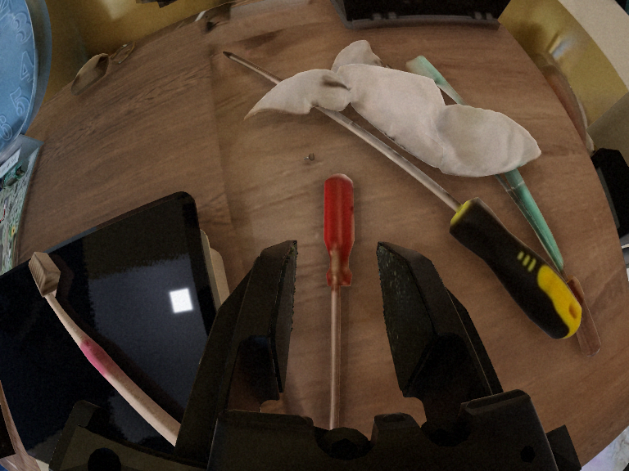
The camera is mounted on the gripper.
Straight-line distance, the red screwdriver seen at column 333, row 225 to the green toothbrush seen at column 522, row 190: 11.3cm.
Straight-line distance, the pink-gripped toothbrush seen at column 138, row 399 to the white crumpled tissue seen at column 350, row 79: 19.9cm.
Straight-line distance, the spot at column 526, row 249 to the spot at column 191, row 281: 15.9cm.
